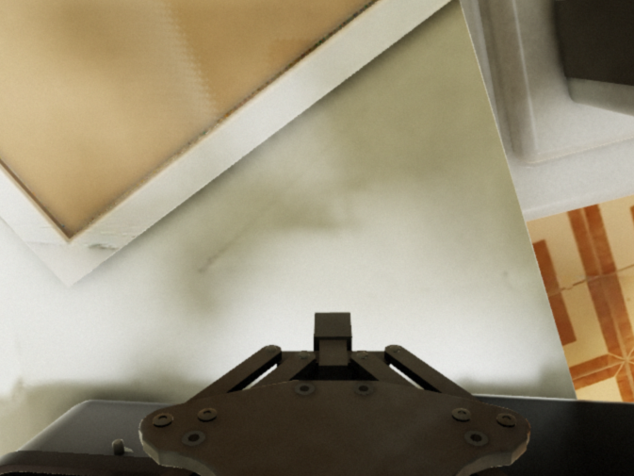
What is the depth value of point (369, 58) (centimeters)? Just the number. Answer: 28.6
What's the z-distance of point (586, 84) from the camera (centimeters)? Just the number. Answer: 66.2
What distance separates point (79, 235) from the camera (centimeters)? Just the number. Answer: 31.7
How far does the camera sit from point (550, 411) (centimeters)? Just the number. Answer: 32.6
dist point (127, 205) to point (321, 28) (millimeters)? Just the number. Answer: 137
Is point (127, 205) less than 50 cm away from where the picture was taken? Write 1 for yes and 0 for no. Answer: 1
